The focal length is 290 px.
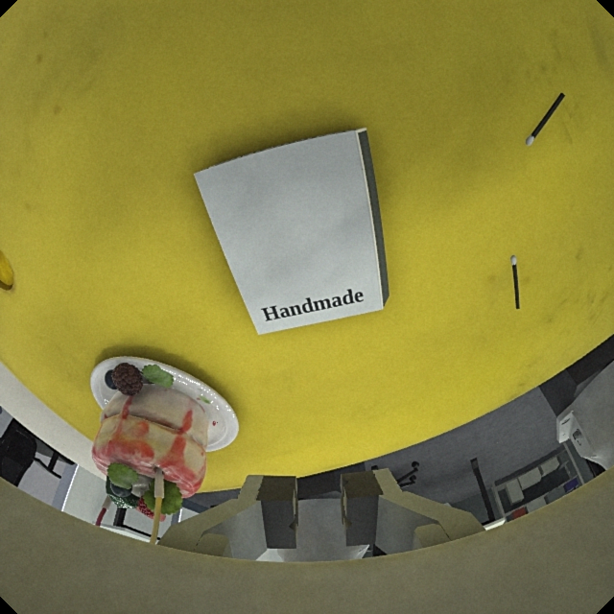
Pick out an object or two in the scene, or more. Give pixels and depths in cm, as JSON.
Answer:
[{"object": "white matchbox", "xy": [296, 251], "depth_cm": 12.3}, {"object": "cake", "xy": [172, 414], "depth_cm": 16.3}]

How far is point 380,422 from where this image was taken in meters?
0.225

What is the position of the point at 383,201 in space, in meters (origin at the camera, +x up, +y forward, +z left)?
(0.047, 0.121, -0.034)

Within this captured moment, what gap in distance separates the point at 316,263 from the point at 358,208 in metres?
0.030

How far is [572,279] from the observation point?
0.480 ft

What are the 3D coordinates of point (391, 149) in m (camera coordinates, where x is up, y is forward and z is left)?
(0.067, 0.107, -0.036)

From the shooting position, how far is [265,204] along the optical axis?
11.0 centimetres

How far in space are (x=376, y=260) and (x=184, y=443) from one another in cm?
15.5

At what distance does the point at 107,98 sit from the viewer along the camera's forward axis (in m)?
0.084

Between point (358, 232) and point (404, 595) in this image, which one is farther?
point (358, 232)

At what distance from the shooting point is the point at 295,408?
20.8cm

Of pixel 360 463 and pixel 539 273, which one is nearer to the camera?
pixel 539 273

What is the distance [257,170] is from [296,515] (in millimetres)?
119

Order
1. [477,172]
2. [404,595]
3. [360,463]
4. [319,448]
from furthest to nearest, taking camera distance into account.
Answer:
[360,463]
[319,448]
[477,172]
[404,595]

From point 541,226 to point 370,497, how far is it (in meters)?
0.165

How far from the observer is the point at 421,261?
5.49 inches

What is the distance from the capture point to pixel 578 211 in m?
0.117

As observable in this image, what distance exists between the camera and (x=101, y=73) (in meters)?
0.076
